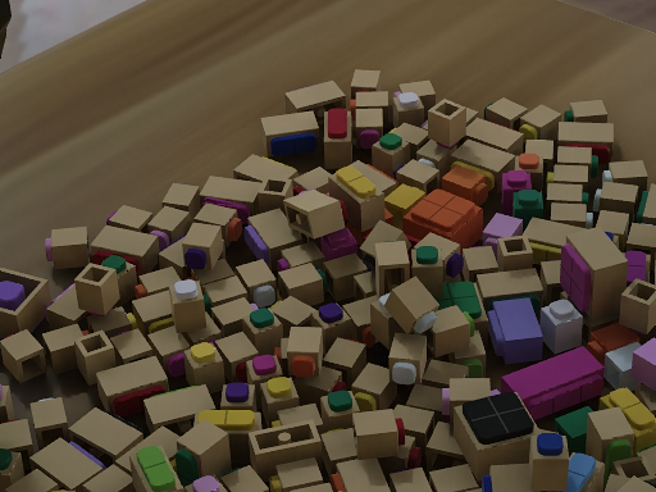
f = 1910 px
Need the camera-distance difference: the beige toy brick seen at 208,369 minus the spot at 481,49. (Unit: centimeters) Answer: -13.2
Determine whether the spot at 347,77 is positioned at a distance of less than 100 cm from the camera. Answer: Yes.
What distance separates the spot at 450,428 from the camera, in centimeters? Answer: 45.7
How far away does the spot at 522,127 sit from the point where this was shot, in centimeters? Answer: 55.9
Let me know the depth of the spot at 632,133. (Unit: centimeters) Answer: 56.7
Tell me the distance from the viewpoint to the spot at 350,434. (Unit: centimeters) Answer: 45.5
